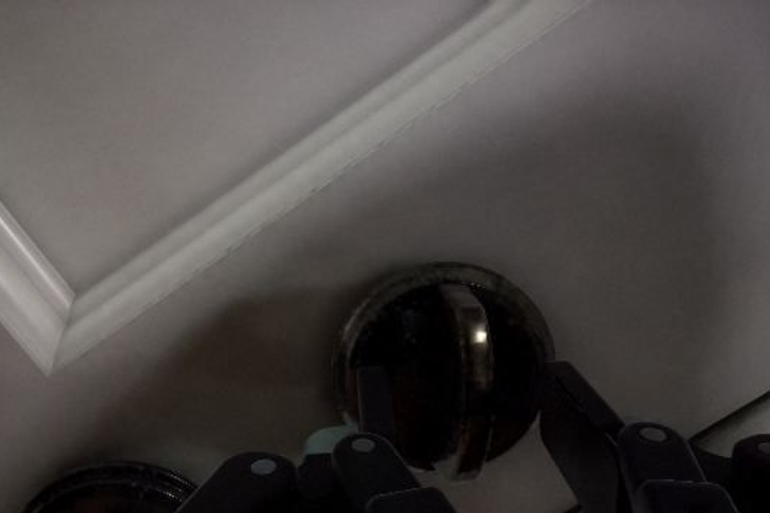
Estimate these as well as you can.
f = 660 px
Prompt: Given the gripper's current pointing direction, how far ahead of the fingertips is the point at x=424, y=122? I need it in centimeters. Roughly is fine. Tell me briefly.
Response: Around 2 centimetres forward.

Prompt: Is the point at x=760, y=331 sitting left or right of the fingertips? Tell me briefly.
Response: Right for the point at x=760, y=331.

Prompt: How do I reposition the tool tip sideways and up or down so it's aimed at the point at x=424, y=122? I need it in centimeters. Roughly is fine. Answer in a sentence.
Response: The offset is 1 centimetre to the left and 7 centimetres up.

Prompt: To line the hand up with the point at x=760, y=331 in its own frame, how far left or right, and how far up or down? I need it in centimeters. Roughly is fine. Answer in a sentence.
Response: The in-plane displacement from the gripper axis to the point at x=760, y=331 amounts to 9 centimetres right and 1 centimetre up.

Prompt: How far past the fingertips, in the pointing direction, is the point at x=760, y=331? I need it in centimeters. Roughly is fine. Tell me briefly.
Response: 2 centimetres or so.

